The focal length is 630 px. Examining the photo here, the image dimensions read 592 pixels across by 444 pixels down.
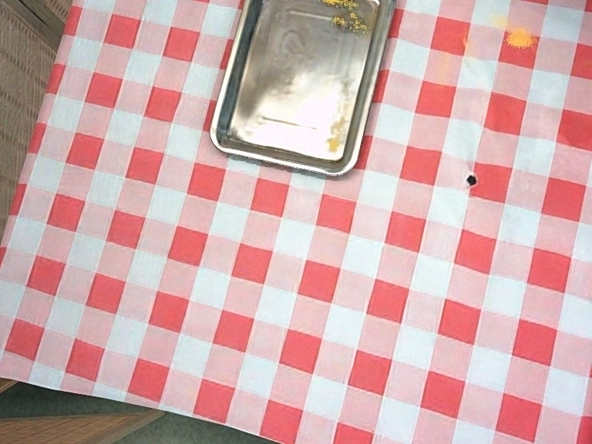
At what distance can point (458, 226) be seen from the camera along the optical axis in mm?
695

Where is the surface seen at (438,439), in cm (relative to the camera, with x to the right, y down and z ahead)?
(15.1, 23.1, 66.4)

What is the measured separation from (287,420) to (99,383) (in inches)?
8.72

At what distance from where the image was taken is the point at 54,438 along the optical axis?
3.815 feet

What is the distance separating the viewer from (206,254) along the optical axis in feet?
2.39

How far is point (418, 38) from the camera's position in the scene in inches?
28.89

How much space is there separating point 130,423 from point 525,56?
3.267 ft

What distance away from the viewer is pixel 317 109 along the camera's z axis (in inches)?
28.94

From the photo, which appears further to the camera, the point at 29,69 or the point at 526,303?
the point at 29,69

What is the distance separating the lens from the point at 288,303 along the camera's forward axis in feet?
2.32

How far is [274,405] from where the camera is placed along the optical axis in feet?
2.27

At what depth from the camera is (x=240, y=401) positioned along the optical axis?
0.69 m

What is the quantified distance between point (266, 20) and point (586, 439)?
23.18 inches

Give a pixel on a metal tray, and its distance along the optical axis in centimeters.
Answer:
(302, 125), 73.4 centimeters

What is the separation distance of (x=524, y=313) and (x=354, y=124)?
0.28 metres

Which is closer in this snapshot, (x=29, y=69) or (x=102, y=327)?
(x=102, y=327)

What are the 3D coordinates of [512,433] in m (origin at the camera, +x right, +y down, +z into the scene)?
(0.227, 0.222, 0.656)

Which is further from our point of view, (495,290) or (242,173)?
(242,173)
